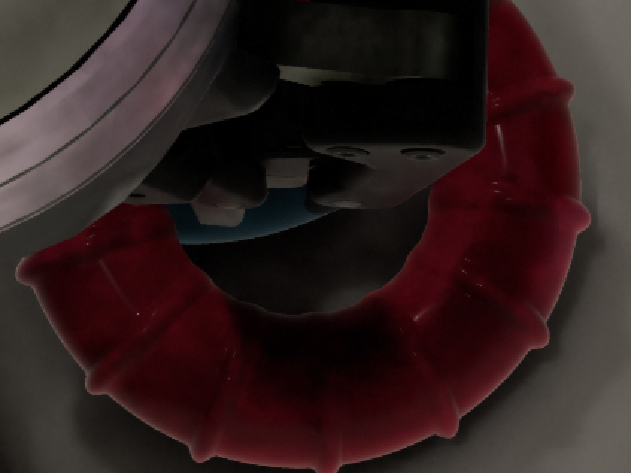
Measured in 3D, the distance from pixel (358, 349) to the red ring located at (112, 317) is 40 millimeters.
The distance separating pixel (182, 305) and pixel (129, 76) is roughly 198 millimeters.
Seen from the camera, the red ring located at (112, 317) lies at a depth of 542 millimeters.
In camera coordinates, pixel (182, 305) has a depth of 543 millimeters.
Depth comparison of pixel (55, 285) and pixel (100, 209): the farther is pixel (55, 285).
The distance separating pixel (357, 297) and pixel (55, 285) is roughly 61 millimeters.
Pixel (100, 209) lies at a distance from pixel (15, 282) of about 169 millimeters.
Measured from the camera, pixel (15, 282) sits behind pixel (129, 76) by 243 millimeters.
